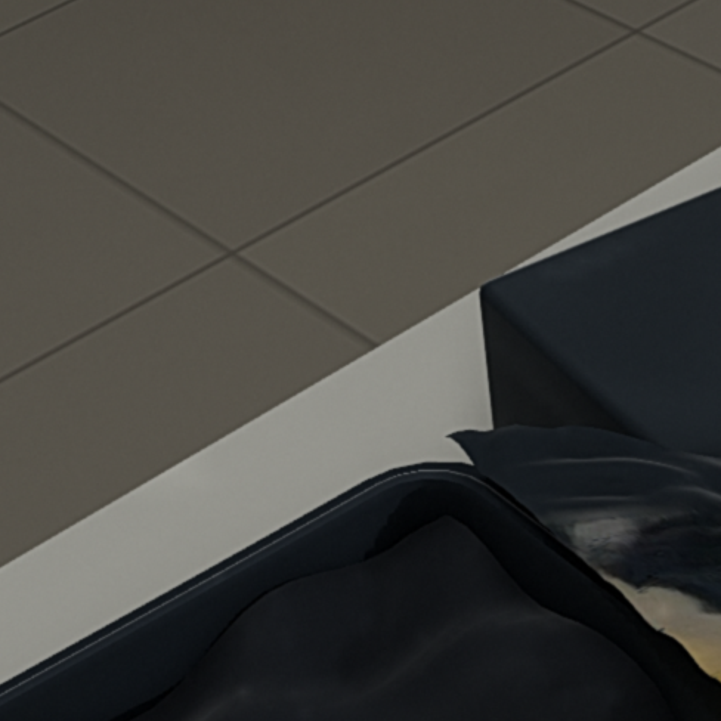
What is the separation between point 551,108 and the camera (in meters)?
2.12

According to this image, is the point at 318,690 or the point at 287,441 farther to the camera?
the point at 287,441

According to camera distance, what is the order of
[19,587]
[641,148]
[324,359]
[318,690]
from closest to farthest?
[318,690] < [19,587] < [324,359] < [641,148]

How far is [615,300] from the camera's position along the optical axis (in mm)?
591

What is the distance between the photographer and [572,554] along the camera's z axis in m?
0.51

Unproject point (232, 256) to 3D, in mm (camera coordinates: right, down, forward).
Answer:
(-94, -76, 2008)

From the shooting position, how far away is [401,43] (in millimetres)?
2223

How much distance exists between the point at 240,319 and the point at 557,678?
1.46 metres

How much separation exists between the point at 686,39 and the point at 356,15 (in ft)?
0.91

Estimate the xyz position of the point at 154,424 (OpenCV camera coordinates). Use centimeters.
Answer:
(-14.0, 4.4, 185.8)

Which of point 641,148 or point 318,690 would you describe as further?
point 641,148

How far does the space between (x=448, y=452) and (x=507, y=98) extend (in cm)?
152.9

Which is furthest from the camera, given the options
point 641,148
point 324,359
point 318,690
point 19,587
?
point 641,148

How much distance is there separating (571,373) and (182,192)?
1.52 m

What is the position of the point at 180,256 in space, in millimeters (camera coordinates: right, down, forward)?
(-132, -77, 2015)

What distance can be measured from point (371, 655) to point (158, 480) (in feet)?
0.41

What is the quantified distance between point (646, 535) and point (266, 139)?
5.383ft

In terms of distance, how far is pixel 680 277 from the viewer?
59.6cm

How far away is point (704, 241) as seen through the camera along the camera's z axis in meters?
0.60

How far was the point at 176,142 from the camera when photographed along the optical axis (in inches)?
84.28

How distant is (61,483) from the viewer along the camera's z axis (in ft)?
5.96

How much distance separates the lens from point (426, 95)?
84.85 inches
